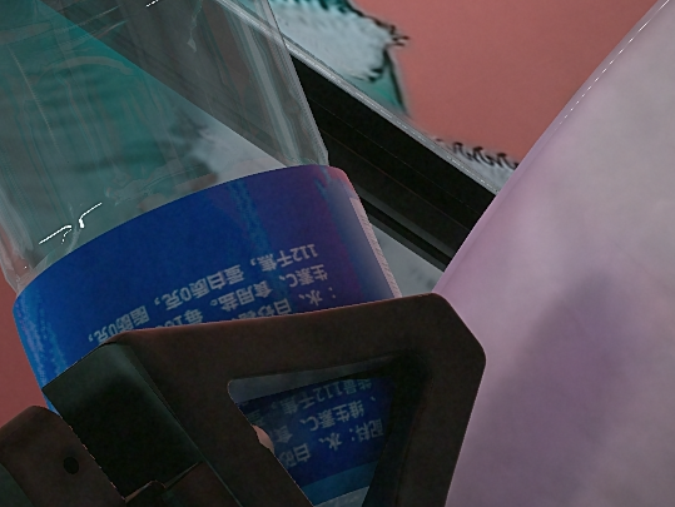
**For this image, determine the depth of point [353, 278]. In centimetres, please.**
about 47.6 cm

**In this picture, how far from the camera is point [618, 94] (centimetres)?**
about 69.9 cm

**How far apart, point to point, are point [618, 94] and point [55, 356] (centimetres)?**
about 25.4 cm

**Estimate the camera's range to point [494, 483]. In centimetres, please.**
about 70.3 cm

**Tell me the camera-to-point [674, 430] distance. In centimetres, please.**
about 71.5 cm

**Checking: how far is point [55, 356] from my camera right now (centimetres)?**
about 47.8 cm

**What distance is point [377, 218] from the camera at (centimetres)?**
about 117.6 cm

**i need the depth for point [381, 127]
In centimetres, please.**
about 116.1 cm

